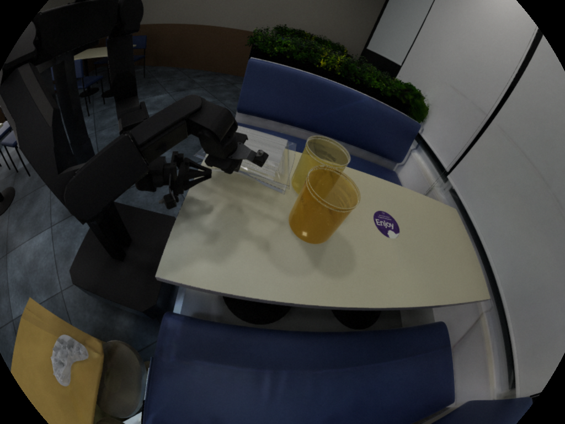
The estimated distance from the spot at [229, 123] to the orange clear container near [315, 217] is 0.285 m.
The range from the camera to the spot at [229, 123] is 0.399 m.
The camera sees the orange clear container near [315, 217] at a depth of 0.509 m.
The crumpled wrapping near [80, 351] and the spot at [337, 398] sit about 0.904 m from each other.
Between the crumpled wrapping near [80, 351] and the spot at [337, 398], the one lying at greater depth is the spot at [337, 398].
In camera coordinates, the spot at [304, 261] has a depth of 0.552 m.
